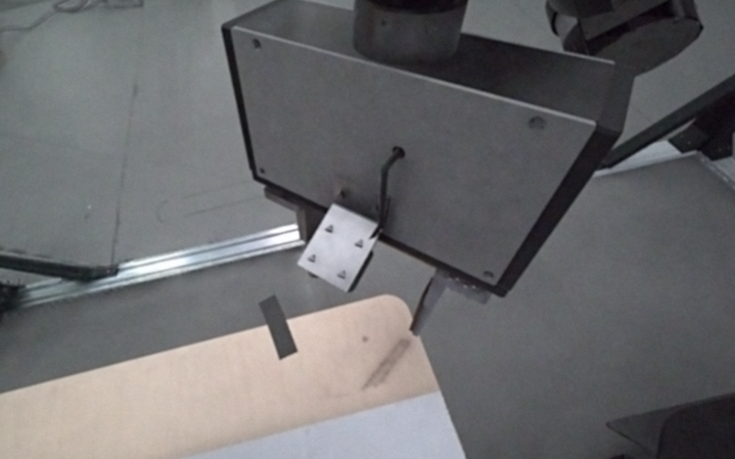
Depth reading at the spot at pixel (568, 90)?
Options: 0.115 m | 0.180 m
=> 0.115 m
Depth reading at the spot at pixel (494, 196)?
Options: 0.131 m | 0.713 m | 0.231 m | 0.406 m
=> 0.131 m
i need the depth for the spot at pixel (123, 386)
Options: 0.339 m | 0.634 m
=> 0.339 m
Which object, the spot at pixel (691, 263) or the spot at pixel (125, 358), has more distance to the camera?
Options: the spot at pixel (691, 263) | the spot at pixel (125, 358)
=> the spot at pixel (691, 263)
Estimate the distance between the camera and the spot at pixel (274, 289).
Options: 1.046 m | 1.792 m | 0.356 m | 0.611 m
=> 1.046 m
What is the distance between the spot at pixel (568, 90) and the spot at pixel (274, 289), measured point to point?
Options: 1.790 m | 1.015 m | 0.576 m | 3.157 m
=> 1.015 m
Is the spot at pixel (132, 261) nearer than 2 m to the camera or not?
Options: Yes | No
=> Yes
